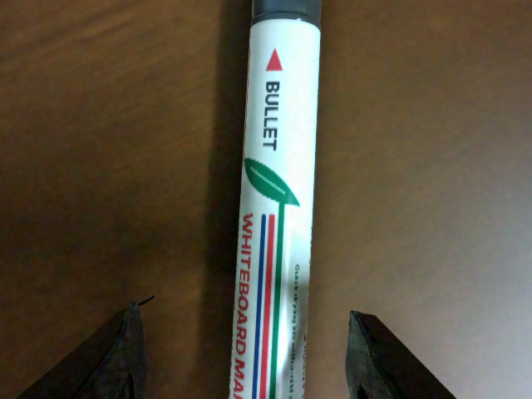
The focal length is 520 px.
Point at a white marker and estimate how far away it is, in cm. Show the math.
Pixel: (281, 298)
Opposite edges: (240, 207), (312, 211)
Size in pixels = √((312 − 240)² + (211 − 207)²) = 72 px
True size ≈ 1.5 cm
Depth = focal length × true size / size in pixels = 520 × 1.5 / 72 = 10.8 cm
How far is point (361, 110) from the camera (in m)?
0.119
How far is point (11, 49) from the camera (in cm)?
11.9
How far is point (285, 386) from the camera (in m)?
0.103
